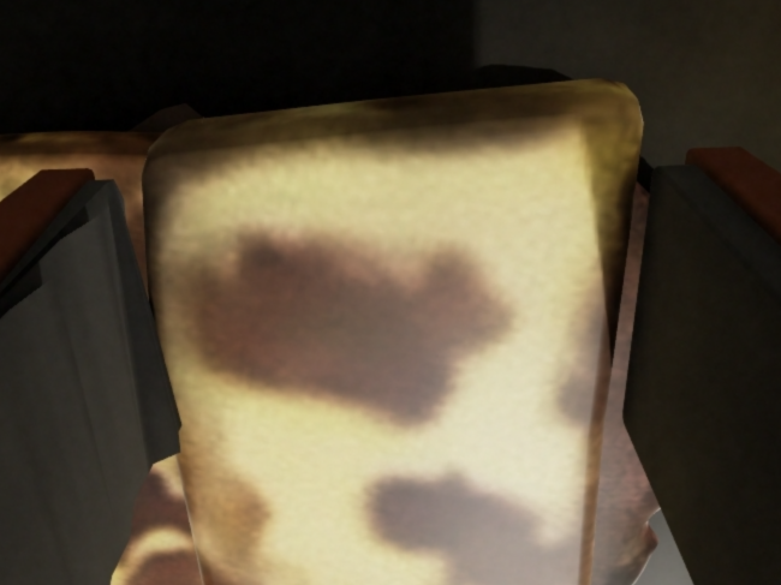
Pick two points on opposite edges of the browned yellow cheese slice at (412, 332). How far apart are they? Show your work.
Physical span ~ 4.0 cm
Opposite edges: (157, 332), (616, 332)
Span in pixels = 616 - 157 = 459 px
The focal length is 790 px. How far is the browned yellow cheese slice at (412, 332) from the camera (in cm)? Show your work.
Distance = focal length * physical span / span in pixels = 790 * 4.0 / 459 = 6.9 cm
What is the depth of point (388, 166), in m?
0.061
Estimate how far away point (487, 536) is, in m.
0.079
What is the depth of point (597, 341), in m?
0.068
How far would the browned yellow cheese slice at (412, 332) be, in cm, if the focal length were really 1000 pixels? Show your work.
Distance = focal length * physical span / span in pixels = 1000 * 4.0 / 459 = 8.7 cm
